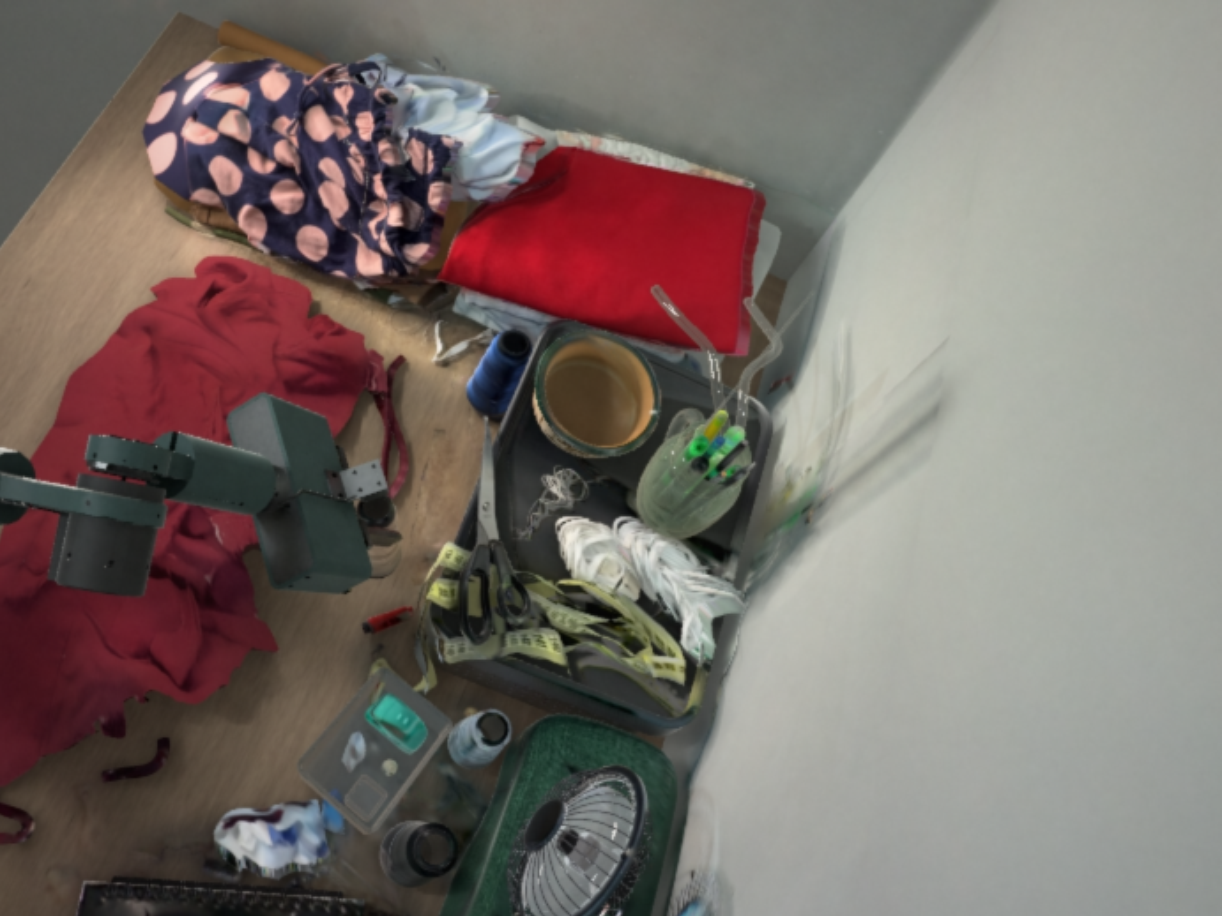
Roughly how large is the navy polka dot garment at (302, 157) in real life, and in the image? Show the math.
Physical span ≈ 35.1 cm
Endpoints: (145, 123), (452, 190)
Apparent span = √((452 - 145)² + (190 - 123)²) = 314 px
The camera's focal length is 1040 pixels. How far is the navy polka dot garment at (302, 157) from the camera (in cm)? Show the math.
Depth = focal length × physical span / apparent span = 1040 × 35.1 / 314 = 116.3 cm
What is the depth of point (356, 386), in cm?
110.5
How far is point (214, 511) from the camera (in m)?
0.976
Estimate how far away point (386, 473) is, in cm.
108.4
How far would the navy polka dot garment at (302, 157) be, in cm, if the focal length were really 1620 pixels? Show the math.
Depth = focal length × physical span / apparent span = 1620 × 35.1 / 314 = 181.1 cm
